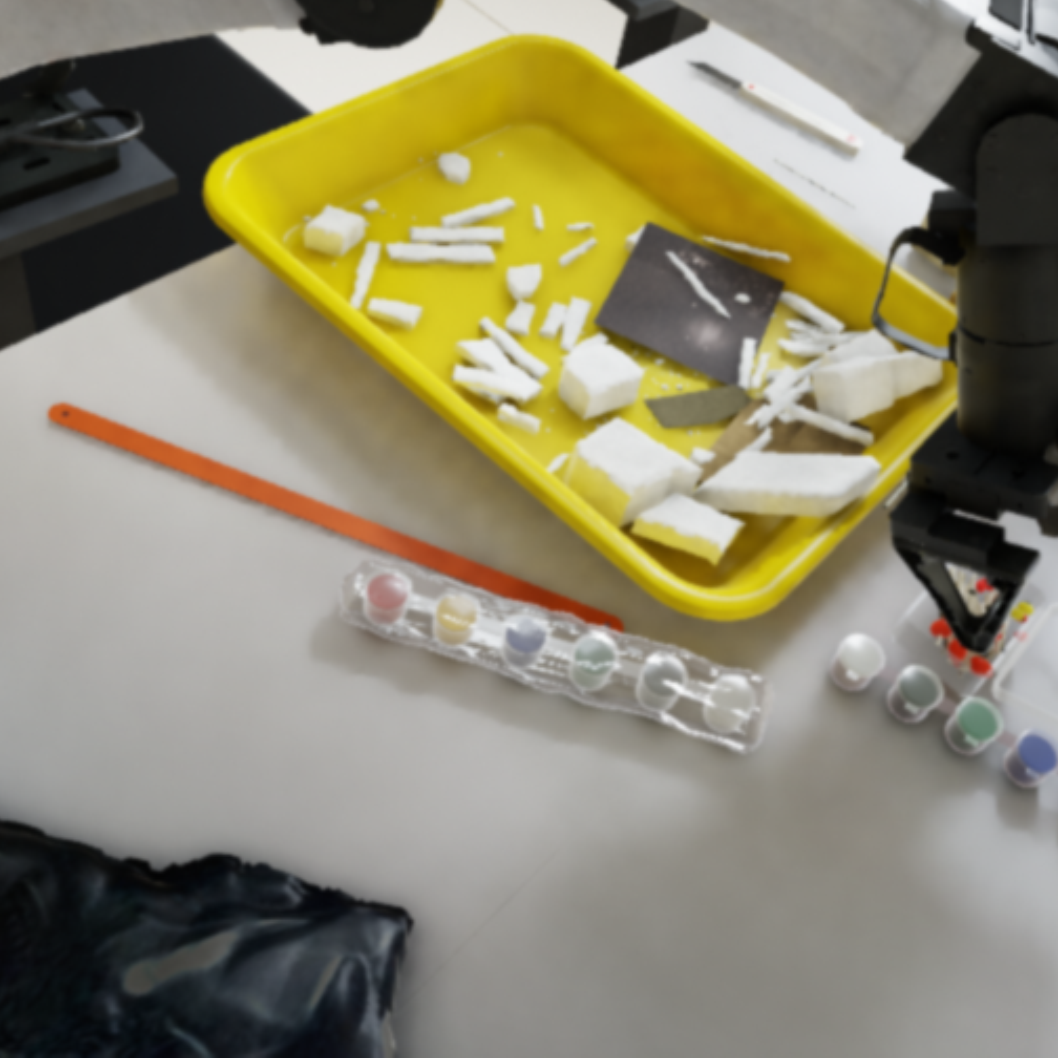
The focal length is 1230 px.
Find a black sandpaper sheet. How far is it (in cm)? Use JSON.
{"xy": [674, 305], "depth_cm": 74.5}
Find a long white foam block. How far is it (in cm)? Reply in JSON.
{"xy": [798, 473], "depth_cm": 62.6}
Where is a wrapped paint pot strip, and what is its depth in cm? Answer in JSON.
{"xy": [595, 676], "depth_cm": 55.5}
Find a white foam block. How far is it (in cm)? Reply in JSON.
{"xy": [639, 492], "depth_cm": 61.9}
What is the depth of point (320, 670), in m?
0.551
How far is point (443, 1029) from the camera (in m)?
0.468
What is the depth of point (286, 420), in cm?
63.5
